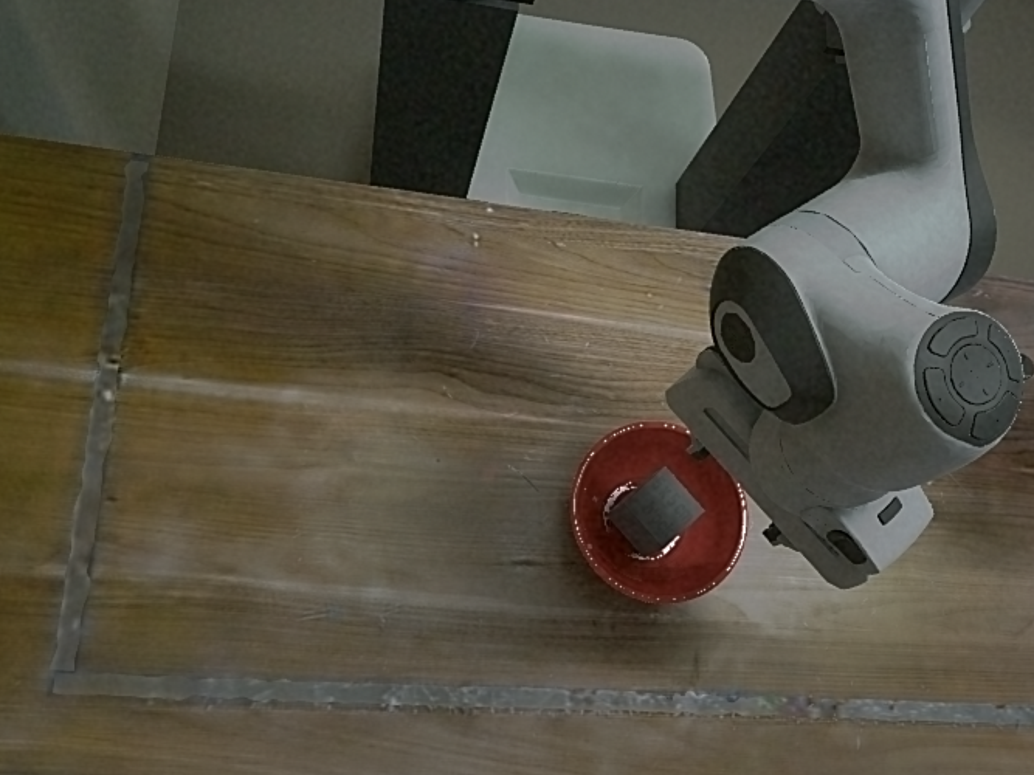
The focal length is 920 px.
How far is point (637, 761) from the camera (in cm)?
81.4
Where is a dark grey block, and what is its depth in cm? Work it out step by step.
Location: (661, 518)
Edge pixels: (628, 538), (684, 488)
Size in pixels = sqrt((684 - 628)^2 + (538 - 488)^2) = 75 px
Physical size ≈ 7.0 cm
Distance from the camera = focal length * physical size / size in pixels = 920 * 7.0 / 75 = 85.9 cm
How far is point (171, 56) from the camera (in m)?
1.817
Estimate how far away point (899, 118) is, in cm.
51.9
